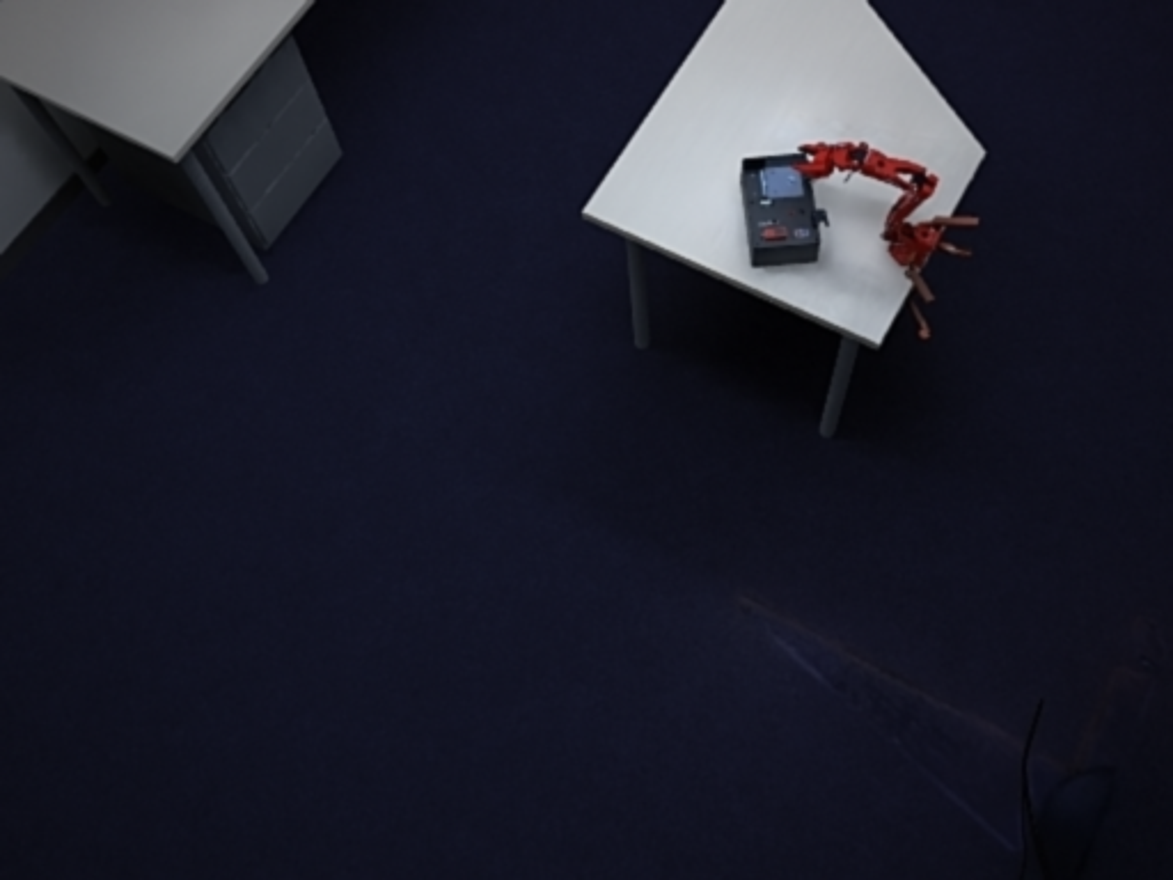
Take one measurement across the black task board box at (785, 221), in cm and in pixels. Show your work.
Real size ≈ 26.7 cm
Edge pixels: (778, 156), (791, 263)
Size in pixels = √((791 − 778)² + (263 − 156)²) = 108 px
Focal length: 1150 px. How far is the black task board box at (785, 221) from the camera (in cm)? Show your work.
Depth = focal length × real size / size in pixels = 1150 × 26.7 / 108 = 284.3 cm
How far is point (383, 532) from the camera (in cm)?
328.5
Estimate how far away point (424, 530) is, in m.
3.278
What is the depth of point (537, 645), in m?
3.115
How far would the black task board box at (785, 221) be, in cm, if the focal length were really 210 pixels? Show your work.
Depth = focal length × real size / size in pixels = 210 × 26.7 / 108 = 51.9 cm
